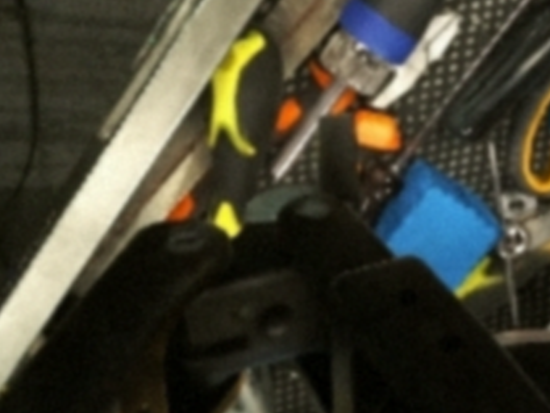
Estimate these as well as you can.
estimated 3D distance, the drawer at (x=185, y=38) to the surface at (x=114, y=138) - 4.5 cm.
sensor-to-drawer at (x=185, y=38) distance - 27.3 cm.
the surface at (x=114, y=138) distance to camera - 28.8 cm.
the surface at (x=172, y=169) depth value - 33.9 cm.
